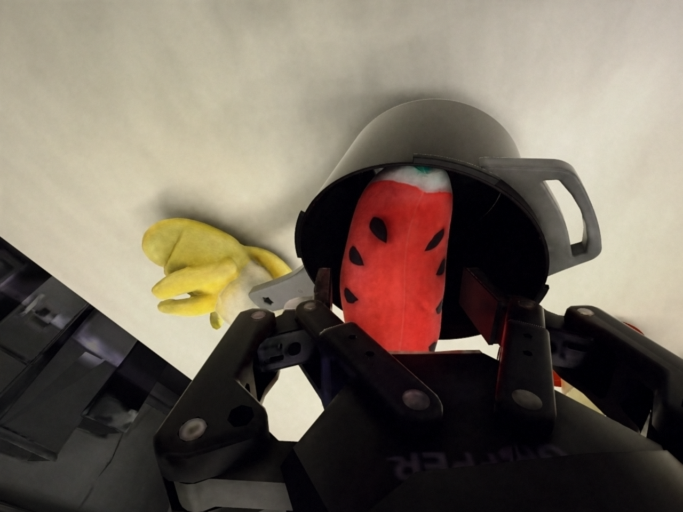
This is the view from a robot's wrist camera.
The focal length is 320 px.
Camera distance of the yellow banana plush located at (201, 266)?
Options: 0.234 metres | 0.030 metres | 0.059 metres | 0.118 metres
0.234 metres
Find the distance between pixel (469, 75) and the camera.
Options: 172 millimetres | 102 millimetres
172 millimetres
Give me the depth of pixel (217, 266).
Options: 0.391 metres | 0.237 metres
0.237 metres
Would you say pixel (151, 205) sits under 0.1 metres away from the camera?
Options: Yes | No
No
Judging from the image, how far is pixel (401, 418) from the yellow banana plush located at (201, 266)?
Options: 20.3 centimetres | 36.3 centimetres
20.3 centimetres
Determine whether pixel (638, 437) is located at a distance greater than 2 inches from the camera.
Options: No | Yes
Yes
